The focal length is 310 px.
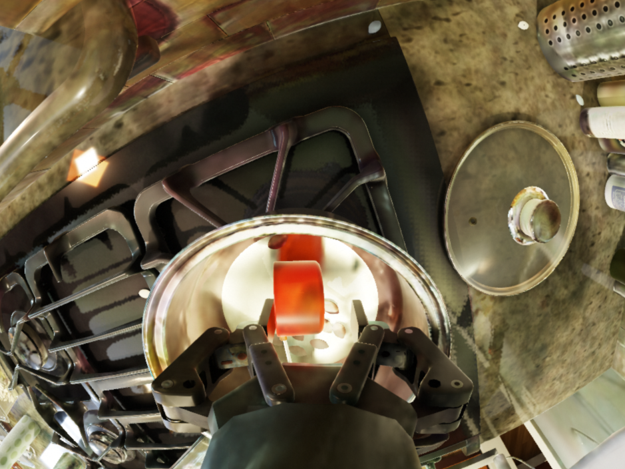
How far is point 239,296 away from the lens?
0.241 meters

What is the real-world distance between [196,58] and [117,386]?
393mm

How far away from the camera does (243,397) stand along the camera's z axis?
114 mm

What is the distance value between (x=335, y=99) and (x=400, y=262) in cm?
17.5

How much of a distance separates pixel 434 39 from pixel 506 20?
9.9 cm

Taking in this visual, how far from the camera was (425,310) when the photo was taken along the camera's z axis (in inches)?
6.30

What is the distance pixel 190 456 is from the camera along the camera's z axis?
7.78 inches

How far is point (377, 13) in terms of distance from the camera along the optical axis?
0.243 m

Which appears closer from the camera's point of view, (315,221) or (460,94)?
(315,221)

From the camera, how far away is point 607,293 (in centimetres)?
32.0

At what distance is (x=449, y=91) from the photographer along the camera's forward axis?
0.857ft

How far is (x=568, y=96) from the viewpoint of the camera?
25.4 centimetres

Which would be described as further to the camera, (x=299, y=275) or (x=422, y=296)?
(x=299, y=275)

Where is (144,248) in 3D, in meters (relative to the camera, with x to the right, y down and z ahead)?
(-0.162, 0.013, 0.273)

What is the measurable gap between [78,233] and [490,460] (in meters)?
0.934

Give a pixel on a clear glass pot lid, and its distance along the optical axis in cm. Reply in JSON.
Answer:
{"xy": [500, 167], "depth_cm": 25.8}

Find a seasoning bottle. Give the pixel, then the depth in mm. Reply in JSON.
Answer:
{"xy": [616, 192], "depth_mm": 258}

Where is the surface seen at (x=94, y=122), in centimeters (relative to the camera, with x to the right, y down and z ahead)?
(-21.4, -11.0, 24.3)

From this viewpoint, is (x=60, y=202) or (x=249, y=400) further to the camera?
(x=60, y=202)
